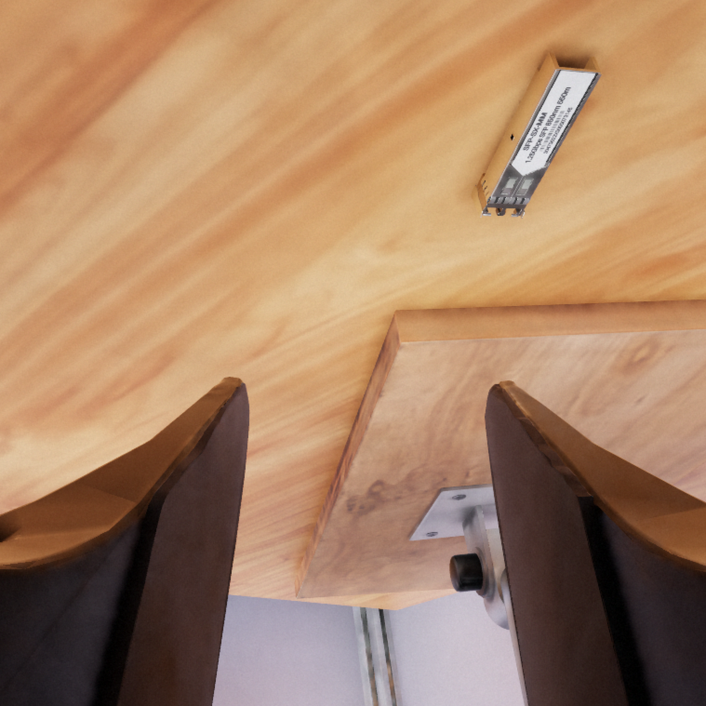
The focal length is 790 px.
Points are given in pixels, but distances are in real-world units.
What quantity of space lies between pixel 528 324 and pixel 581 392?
6.9cm

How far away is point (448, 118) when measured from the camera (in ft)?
0.70

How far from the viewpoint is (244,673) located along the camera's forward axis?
0.75 meters

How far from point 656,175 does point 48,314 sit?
0.21 meters

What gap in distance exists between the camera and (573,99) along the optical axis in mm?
201

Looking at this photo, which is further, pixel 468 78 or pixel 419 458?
pixel 419 458

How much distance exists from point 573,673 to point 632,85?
0.17 meters

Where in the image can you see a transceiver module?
(543, 129)

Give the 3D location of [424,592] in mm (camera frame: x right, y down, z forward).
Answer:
(71, 239, 790)

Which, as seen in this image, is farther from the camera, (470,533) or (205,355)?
(470,533)

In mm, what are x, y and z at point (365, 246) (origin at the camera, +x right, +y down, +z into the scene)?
(4, -35, 261)

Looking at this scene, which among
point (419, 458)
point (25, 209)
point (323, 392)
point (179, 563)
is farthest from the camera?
point (419, 458)

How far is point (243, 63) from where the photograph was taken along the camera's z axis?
0.19 metres

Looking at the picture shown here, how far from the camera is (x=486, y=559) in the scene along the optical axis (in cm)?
46.9

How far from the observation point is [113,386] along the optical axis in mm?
324

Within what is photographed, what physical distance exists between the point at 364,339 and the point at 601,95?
5.39 inches

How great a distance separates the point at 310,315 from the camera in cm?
29.5

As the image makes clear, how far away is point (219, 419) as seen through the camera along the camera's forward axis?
121 millimetres
